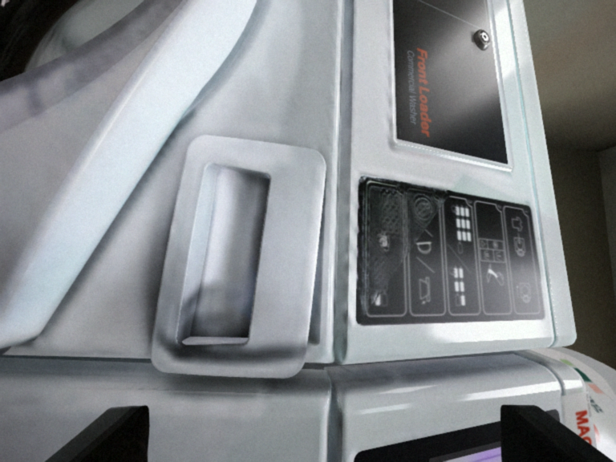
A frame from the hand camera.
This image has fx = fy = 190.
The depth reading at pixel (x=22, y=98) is 4 inches.
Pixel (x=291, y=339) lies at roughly 5 inches from the camera.
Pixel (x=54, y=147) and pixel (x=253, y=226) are 4 inches apart.
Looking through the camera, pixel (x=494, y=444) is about 6 inches away.
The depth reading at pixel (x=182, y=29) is 5 inches.
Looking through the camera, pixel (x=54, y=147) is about 4 inches away.
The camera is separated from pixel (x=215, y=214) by 5 inches.
